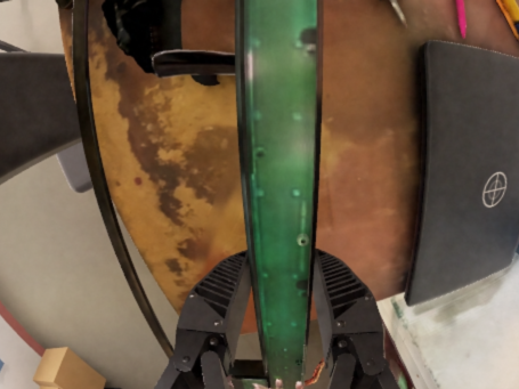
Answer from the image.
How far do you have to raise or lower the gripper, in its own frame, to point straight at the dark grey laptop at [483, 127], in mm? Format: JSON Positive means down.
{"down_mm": -82}
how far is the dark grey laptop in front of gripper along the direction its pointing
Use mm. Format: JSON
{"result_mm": 122}
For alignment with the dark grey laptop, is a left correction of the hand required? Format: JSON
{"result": false}
